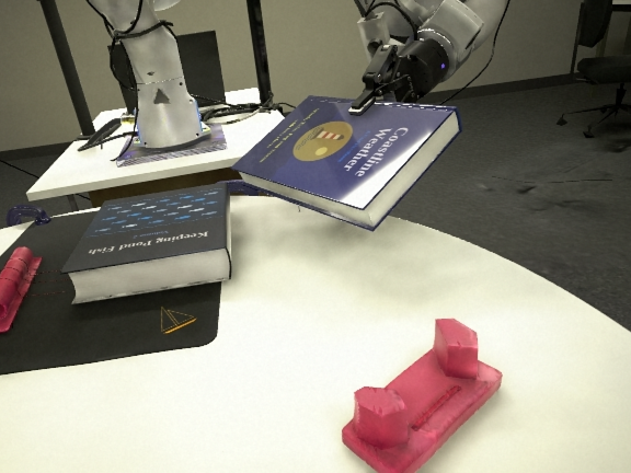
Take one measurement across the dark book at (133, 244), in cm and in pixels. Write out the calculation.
Actual span ≈ 21.1 cm
Endpoints: (70, 255), (229, 230)
Span in the image = √((229 − 70)² + (255 − 230)²) = 161 px
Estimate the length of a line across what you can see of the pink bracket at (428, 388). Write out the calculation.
Actual span ≈ 13.0 cm
Endpoints: (360, 457), (477, 340)
Span in the image = √((477 − 360)² + (457 − 340)²) = 165 px
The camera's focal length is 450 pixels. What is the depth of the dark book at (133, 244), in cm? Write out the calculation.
Distance = focal length × actual span ÷ span in the image = 450 × 21.1 ÷ 161 = 59.0 cm
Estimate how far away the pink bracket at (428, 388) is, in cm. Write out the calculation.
Distance = focal length × actual span ÷ span in the image = 450 × 13.0 ÷ 165 = 35.5 cm
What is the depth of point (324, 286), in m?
0.544
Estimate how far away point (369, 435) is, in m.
0.328
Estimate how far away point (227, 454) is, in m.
0.356
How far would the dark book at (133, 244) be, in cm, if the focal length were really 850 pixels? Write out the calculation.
Distance = focal length × actual span ÷ span in the image = 850 × 21.1 ÷ 161 = 111.4 cm
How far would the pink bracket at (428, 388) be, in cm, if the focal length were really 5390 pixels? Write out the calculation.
Distance = focal length × actual span ÷ span in the image = 5390 × 13.0 ÷ 165 = 424.7 cm
